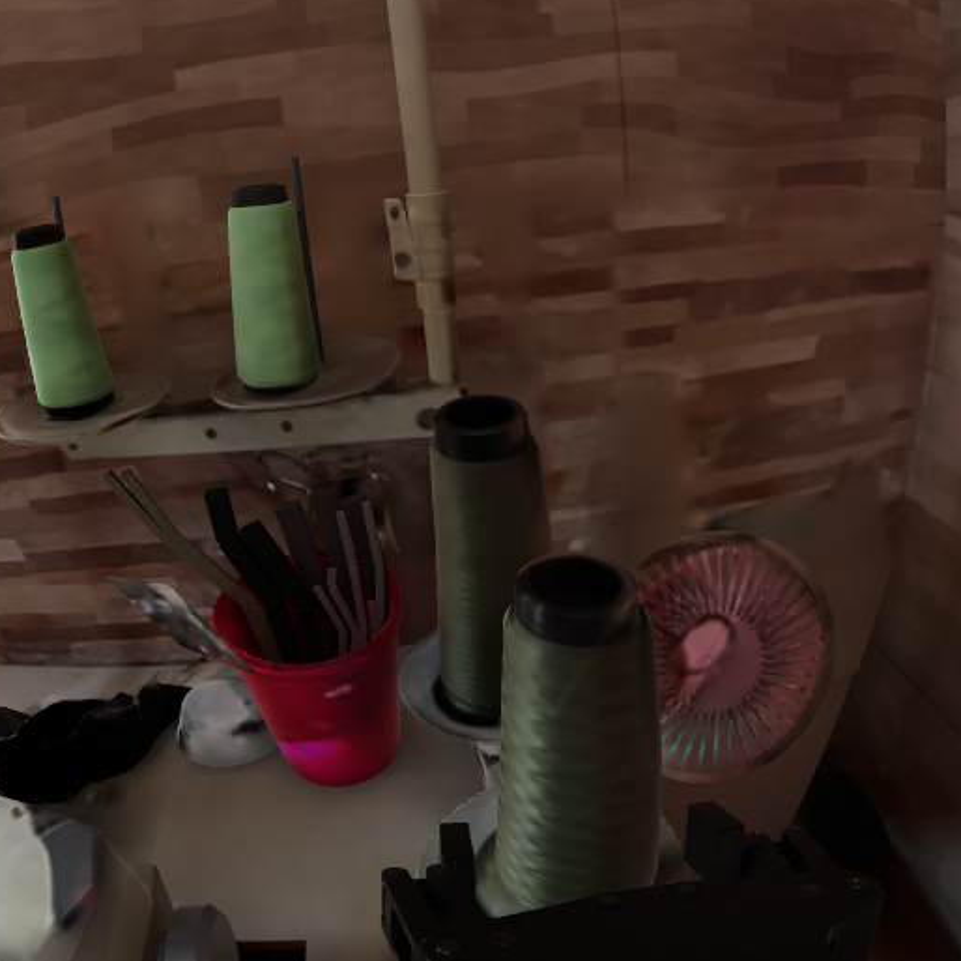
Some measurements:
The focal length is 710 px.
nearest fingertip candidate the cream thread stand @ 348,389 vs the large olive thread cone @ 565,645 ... large olive thread cone
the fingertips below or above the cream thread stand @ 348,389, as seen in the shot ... below
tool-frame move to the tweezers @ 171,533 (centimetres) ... left: 19.3 / up: 8.6 / forward: 25.5
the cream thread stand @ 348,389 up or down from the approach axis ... up
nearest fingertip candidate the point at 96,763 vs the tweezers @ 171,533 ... tweezers @ 171,533
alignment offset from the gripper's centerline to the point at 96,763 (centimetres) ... left: 27.1 / down: 9.0
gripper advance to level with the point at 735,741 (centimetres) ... 22.8
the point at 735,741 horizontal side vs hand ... right
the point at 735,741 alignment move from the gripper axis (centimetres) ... right: 15.6 / down: 5.0
